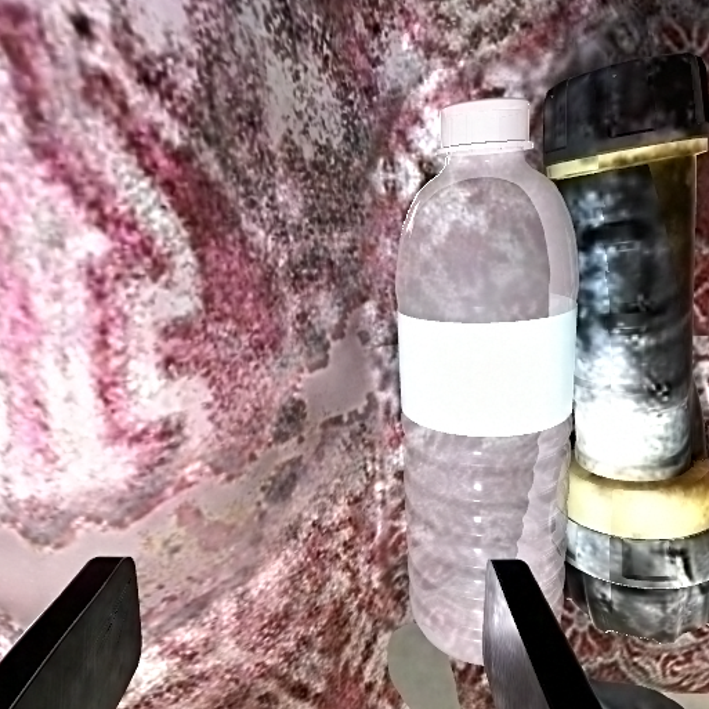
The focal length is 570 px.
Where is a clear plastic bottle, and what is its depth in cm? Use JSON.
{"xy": [494, 285], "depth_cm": 16.8}
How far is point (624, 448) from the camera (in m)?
0.205
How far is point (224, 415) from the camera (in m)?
0.156
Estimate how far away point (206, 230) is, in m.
0.140
